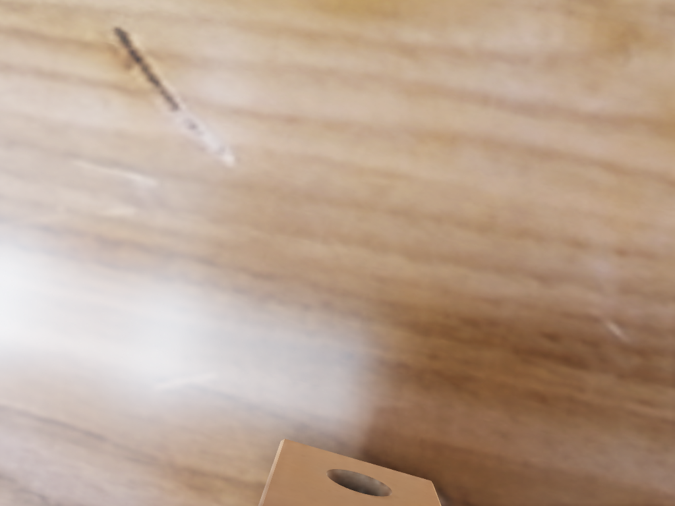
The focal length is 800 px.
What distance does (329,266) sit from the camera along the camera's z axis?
172mm

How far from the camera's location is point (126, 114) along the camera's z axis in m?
0.173

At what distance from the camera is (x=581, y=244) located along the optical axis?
17.0 centimetres

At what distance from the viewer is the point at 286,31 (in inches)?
6.72

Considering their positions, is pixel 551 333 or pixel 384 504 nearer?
pixel 384 504

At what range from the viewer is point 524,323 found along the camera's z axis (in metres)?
0.171

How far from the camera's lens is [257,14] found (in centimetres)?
17.1

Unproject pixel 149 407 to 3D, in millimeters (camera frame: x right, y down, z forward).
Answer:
(-41, 34, 174)

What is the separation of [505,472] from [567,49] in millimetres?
91

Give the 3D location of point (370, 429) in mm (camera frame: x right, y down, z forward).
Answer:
(7, 38, 173)

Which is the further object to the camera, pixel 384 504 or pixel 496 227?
pixel 496 227

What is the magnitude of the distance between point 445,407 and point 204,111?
82 millimetres

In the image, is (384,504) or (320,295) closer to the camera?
(384,504)

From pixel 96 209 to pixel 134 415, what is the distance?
0.046 m

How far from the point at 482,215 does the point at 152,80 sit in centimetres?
7.6

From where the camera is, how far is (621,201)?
169mm

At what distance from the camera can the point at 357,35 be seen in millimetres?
170

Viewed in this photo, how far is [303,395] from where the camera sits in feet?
0.567

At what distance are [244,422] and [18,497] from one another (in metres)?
0.053

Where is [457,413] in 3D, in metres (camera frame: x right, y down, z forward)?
(0.026, 0.034, 0.172)

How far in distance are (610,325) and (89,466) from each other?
0.381ft
